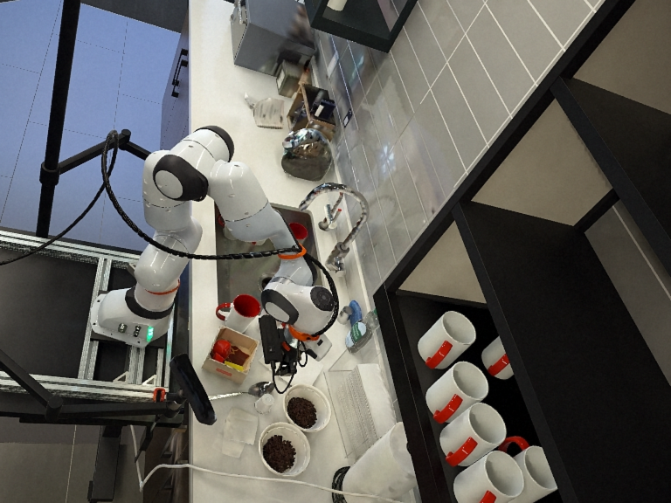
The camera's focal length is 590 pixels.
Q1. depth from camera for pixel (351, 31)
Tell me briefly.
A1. Its depth is about 2.17 m.

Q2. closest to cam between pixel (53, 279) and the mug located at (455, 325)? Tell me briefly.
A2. The mug located at (455, 325) is nearer.

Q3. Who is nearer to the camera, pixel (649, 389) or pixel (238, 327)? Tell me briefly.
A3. pixel (649, 389)

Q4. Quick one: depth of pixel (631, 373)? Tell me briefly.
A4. Estimated at 1.01 m.

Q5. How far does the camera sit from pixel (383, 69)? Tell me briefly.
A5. Approximately 2.28 m.

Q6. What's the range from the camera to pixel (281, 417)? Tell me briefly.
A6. About 1.76 m.

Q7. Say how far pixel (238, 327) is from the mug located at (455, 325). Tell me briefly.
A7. It's about 0.82 m.

